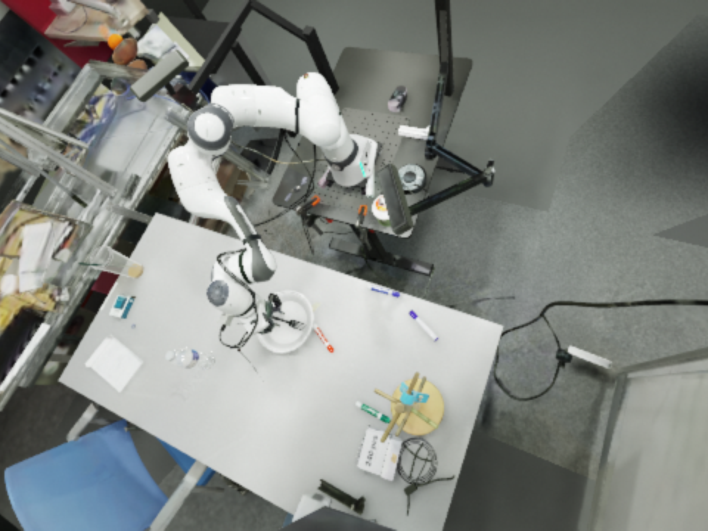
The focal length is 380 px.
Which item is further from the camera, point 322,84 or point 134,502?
point 134,502

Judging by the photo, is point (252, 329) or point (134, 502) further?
point (134, 502)

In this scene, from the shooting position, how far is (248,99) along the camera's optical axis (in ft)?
3.481

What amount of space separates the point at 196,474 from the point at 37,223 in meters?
1.322

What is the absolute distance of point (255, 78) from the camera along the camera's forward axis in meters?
2.184

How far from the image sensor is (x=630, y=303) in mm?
788

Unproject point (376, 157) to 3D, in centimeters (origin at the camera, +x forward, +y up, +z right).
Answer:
(146.2, 42.2, 9.5)

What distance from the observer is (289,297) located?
55.07 inches

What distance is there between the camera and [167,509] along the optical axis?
4.422ft

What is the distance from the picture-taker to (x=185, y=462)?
63.91 inches

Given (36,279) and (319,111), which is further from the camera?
(36,279)

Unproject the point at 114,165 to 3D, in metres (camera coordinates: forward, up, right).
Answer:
(1.938, 0.486, -1.154)

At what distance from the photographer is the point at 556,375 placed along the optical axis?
1.701 meters

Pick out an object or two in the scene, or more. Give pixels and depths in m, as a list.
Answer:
- white paper (115, 359): 1.537 m
- wooden stand (424, 424): 1.128 m
- clear water bottle (188, 356): 1.283 m
- plastic cup (132, 267): 1.596 m

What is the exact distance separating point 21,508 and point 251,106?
143.9 cm

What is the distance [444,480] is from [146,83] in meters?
1.393

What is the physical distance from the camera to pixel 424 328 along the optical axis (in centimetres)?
122.0

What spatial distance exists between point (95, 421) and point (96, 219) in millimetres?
880
